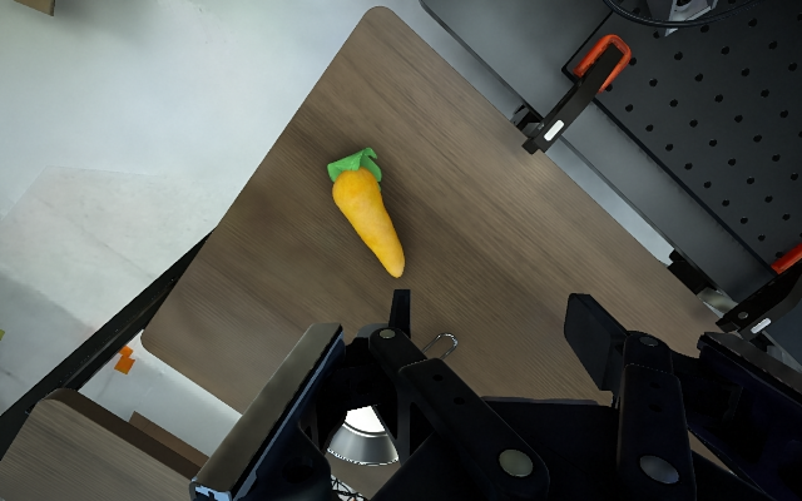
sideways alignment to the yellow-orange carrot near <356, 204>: left by 8.4 cm
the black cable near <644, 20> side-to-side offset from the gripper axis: right by 10.7 cm
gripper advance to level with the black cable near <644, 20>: 11.6 cm
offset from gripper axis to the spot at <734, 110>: right by 23.5 cm / up by 8.6 cm
